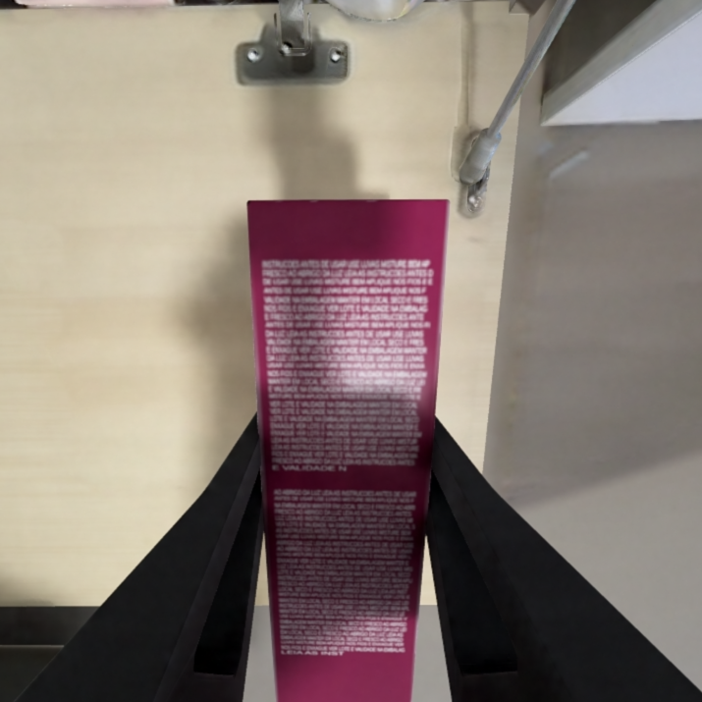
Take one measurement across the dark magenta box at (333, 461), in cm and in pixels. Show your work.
True size ≈ 4.8 cm
Edge pixels: (261, 461), (431, 461)
Size in the image = 431 − 261 = 170 px
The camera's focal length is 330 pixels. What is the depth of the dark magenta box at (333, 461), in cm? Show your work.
Depth = focal length × true size / size in the image = 330 × 4.8 / 170 = 9.3 cm
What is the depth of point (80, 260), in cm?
22.9
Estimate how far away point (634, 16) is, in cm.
21.7
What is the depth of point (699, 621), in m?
0.34
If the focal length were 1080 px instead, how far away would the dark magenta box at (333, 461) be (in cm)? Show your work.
Depth = focal length × true size / size in the image = 1080 × 4.8 / 170 = 30.5 cm
